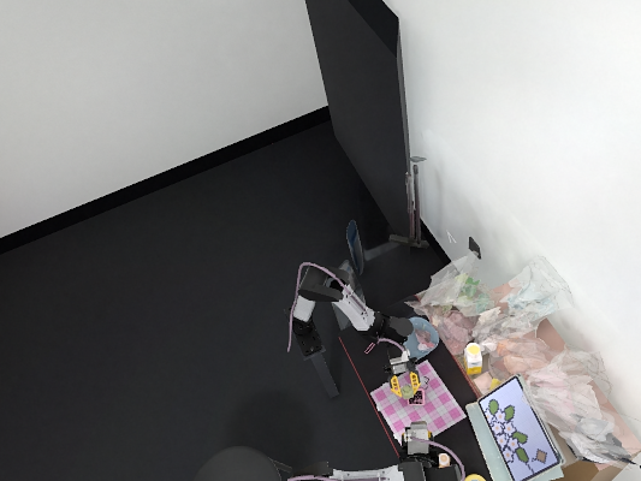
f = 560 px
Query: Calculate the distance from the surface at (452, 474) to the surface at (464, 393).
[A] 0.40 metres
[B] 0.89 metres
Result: A
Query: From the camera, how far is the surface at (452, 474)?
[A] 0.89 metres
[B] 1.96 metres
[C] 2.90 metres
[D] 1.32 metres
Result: D
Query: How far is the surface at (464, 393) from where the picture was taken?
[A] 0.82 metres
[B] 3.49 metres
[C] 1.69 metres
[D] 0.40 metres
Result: C
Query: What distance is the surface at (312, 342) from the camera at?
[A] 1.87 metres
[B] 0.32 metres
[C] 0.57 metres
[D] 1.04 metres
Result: A
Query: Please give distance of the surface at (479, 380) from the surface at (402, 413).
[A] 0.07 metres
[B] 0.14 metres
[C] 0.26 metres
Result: C
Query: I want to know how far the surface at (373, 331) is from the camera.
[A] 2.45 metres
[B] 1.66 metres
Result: B
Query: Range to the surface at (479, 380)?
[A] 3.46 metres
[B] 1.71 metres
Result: B
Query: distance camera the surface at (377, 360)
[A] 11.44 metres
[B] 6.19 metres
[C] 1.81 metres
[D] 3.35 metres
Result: C
